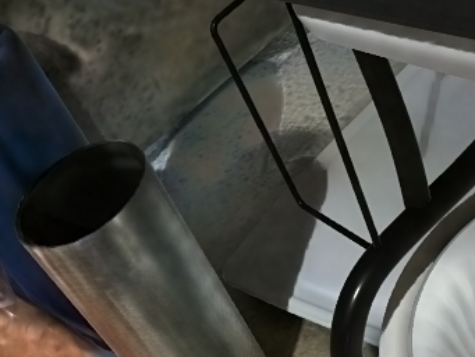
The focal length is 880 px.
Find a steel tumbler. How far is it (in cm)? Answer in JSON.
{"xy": [146, 248], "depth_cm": 44.1}
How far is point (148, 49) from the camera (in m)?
0.771
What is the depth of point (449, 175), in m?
0.394
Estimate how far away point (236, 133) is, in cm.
76.0
